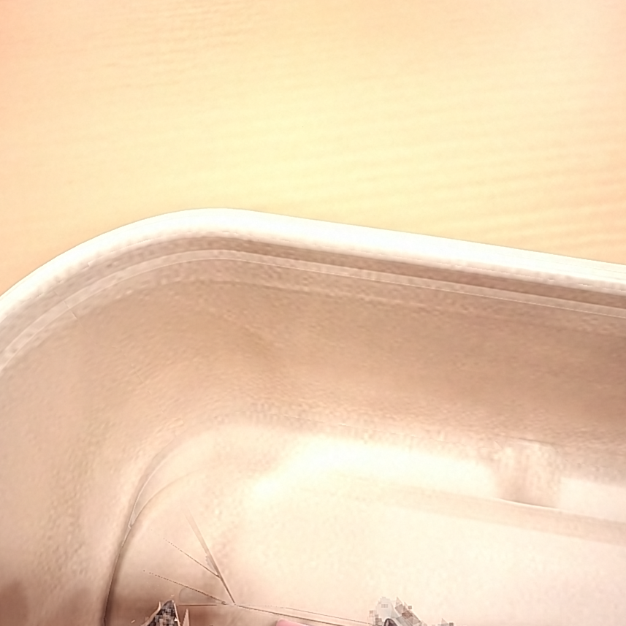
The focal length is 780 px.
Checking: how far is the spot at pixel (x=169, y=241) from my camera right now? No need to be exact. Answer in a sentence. The distance from the camera to the spot at pixel (x=169, y=241) is 12 centimetres.
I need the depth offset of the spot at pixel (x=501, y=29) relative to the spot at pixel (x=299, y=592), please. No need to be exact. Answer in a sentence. The depth of the spot at pixel (x=501, y=29) exceeds that of the spot at pixel (x=299, y=592) by 4 centimetres.
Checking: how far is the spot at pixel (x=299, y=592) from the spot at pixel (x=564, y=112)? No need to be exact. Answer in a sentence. As the crow flies, the spot at pixel (x=299, y=592) to the spot at pixel (x=564, y=112) is 12 centimetres.
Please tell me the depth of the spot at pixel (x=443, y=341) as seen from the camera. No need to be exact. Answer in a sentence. From the lens, the spot at pixel (x=443, y=341) is about 13 centimetres away.
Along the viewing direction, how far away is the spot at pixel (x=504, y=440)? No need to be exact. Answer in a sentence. The spot at pixel (x=504, y=440) appears at a camera distance of 15 centimetres.
